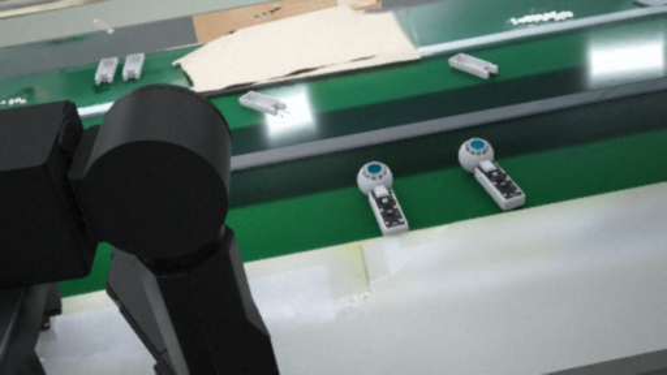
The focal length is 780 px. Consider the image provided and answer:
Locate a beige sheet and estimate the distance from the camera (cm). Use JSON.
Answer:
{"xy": [325, 35], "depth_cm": 205.4}

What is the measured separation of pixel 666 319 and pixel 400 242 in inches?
16.99

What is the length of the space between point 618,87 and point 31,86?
56.73 inches

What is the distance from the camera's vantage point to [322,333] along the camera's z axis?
3.862 ft

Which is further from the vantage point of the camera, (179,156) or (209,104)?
(209,104)

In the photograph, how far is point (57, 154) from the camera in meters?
0.631

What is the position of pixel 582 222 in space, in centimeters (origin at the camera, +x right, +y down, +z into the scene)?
(42.3, 5.9, 132.0)

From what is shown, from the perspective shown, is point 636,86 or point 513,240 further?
point 636,86

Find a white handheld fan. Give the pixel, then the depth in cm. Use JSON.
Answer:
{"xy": [499, 185], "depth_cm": 140.0}

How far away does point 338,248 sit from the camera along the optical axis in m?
1.339

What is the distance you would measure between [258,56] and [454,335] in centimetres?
108.4

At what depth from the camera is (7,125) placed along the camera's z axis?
2.163ft

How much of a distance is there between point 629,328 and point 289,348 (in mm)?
493

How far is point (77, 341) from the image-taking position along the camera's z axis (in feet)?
4.021

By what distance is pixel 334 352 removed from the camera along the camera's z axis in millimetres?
1144

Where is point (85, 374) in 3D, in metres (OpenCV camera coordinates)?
(-0.372, 0.280, 1.167)

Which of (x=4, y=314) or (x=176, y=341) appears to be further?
(x=176, y=341)

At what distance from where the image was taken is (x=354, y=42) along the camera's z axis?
2.003 metres

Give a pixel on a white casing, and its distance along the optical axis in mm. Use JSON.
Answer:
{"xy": [266, 102], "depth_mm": 1810}

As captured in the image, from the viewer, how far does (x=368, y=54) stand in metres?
1.938
